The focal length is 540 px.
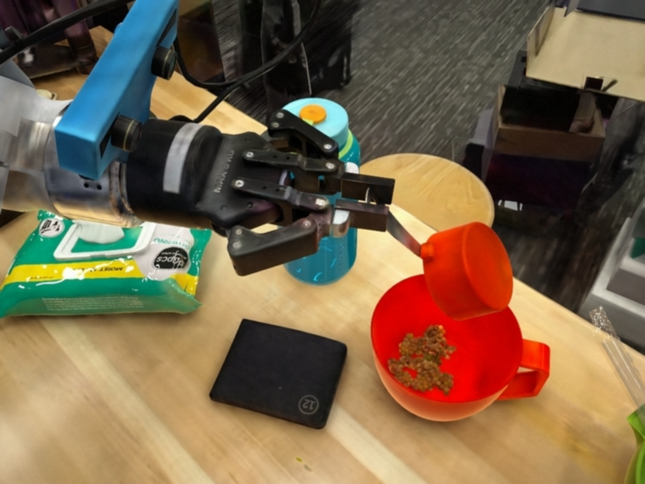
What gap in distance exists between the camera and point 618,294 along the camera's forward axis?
1.638m

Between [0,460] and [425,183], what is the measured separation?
0.963 metres

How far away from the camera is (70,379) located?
567 millimetres

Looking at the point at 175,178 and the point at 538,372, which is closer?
the point at 175,178

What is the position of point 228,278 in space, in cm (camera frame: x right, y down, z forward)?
(-11.3, 4.4, 65.3)

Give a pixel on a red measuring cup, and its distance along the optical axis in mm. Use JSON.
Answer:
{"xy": [465, 276], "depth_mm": 391}

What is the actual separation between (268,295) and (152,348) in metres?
0.140

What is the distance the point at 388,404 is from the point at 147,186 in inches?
12.75

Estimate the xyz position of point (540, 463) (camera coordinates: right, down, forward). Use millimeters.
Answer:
(200, 203, 499)

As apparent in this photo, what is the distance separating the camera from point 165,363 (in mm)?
577

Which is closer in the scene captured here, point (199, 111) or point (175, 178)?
point (175, 178)

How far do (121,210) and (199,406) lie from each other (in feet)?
0.823

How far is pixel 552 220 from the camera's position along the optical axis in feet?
6.340

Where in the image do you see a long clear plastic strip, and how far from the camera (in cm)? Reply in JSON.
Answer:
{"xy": [605, 328], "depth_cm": 44.8}

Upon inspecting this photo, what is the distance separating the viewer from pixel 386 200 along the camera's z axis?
384 mm

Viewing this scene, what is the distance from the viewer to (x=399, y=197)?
3.957ft

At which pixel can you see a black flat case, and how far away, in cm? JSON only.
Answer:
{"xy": [271, 382], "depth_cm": 54.2}

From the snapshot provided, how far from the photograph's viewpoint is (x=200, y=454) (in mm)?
512

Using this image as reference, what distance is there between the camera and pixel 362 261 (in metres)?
0.666

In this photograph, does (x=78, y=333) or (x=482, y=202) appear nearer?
(x=78, y=333)
